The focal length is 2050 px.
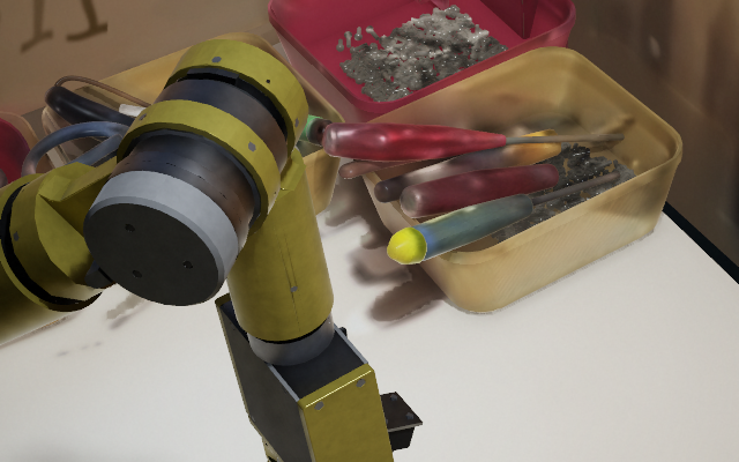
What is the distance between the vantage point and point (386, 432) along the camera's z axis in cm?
100.4

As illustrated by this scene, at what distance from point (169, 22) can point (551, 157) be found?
13.15 inches

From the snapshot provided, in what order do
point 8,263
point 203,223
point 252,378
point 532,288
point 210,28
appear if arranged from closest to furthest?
point 203,223 < point 8,263 < point 252,378 < point 532,288 < point 210,28

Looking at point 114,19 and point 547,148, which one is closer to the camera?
point 547,148

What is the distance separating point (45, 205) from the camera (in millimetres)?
905

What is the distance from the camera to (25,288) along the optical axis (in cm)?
91.8

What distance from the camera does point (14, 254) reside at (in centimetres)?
92.2

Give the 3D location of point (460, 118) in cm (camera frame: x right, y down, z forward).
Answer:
(6.3, -7.8, 142.3)

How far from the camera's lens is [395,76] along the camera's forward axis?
1.49 metres

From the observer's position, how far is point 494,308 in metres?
1.33

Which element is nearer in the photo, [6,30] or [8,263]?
[8,263]

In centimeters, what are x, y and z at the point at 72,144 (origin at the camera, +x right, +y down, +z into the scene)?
(-20.9, -6.1, 144.2)

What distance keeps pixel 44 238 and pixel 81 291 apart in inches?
1.27

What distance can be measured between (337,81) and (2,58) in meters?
0.26

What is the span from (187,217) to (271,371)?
0.601 feet

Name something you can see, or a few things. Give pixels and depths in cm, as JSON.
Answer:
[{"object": "blue-grey handled scissors", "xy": [35, 156], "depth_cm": 133.1}, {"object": "blue-grey screwdriver", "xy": [463, 222], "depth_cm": 127.5}]

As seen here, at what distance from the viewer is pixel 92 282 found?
86.3cm

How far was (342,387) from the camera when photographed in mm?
968
